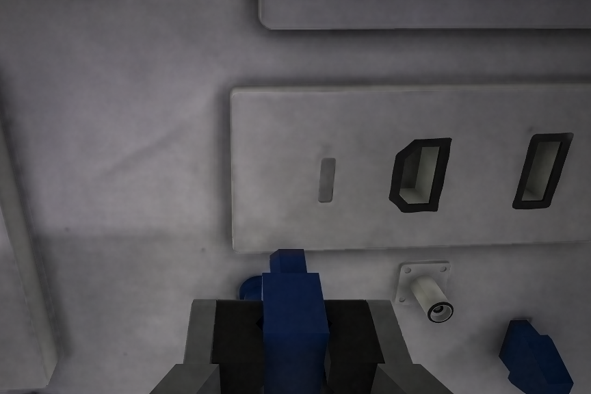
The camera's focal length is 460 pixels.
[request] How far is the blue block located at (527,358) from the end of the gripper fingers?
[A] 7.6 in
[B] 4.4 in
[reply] B
